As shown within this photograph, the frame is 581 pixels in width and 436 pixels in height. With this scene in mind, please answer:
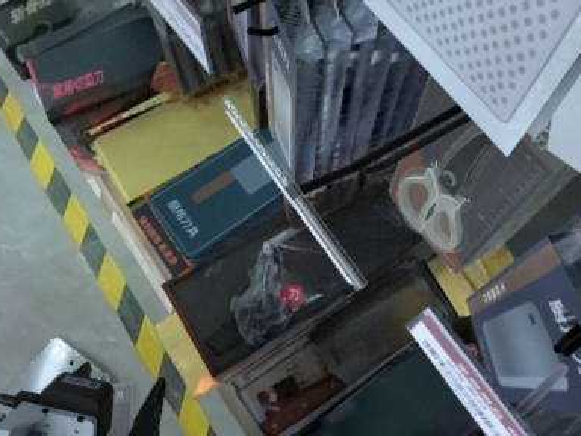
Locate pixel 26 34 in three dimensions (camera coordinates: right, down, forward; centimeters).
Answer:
(-36.0, -25.0, 73.4)

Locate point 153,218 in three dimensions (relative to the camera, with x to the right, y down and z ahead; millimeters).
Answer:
(-178, 1, 698)

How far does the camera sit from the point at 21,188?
98.8 centimetres

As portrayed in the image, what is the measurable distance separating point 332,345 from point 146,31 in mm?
485

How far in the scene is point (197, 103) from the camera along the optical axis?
0.756 metres

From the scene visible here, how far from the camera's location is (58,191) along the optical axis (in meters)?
0.985

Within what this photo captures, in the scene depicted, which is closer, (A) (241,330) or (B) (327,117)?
(B) (327,117)

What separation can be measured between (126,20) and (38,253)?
434mm

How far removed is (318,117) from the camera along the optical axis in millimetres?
433

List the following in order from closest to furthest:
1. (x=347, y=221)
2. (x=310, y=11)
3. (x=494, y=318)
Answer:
(x=310, y=11)
(x=494, y=318)
(x=347, y=221)

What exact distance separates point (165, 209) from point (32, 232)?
0.415m

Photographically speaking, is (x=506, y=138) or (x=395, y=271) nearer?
(x=506, y=138)

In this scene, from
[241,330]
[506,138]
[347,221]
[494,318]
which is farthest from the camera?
[347,221]

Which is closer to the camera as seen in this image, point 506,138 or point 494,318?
point 506,138

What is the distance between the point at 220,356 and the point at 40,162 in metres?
0.615

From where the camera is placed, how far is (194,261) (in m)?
0.652

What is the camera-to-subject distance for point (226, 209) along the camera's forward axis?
671 mm

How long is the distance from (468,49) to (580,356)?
0.211 metres

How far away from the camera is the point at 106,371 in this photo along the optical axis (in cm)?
86.2

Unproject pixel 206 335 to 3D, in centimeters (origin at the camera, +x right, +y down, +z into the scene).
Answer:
(-9.7, 13.5, 61.8)

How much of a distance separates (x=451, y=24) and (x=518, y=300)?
23.8 cm

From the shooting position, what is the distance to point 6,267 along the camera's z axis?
36.61 inches

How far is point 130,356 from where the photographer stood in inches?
34.28
